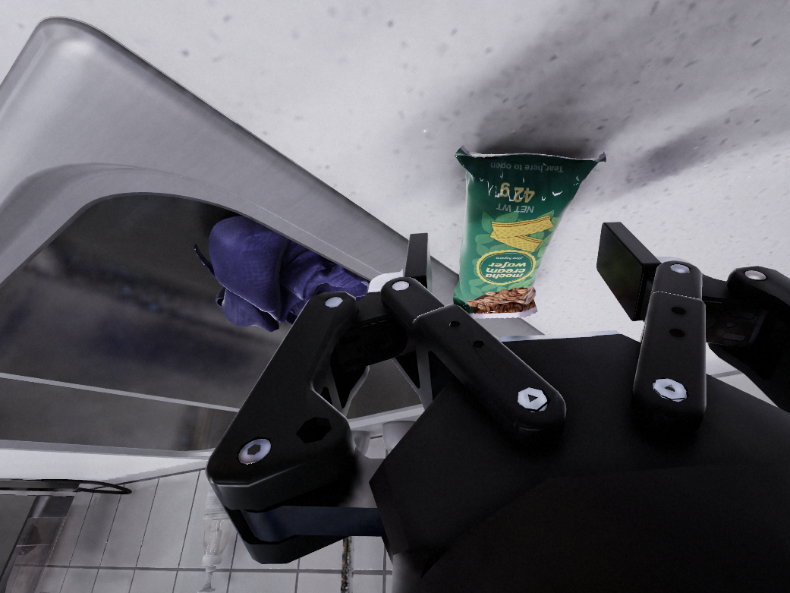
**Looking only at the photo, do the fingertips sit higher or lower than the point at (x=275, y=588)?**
higher

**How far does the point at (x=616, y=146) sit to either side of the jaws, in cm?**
4.2cm right

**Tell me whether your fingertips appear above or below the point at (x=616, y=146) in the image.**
below

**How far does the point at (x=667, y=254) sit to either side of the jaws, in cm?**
10.4cm right

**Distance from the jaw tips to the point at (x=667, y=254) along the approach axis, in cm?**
5.8cm

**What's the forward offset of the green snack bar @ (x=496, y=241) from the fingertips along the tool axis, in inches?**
0.2in

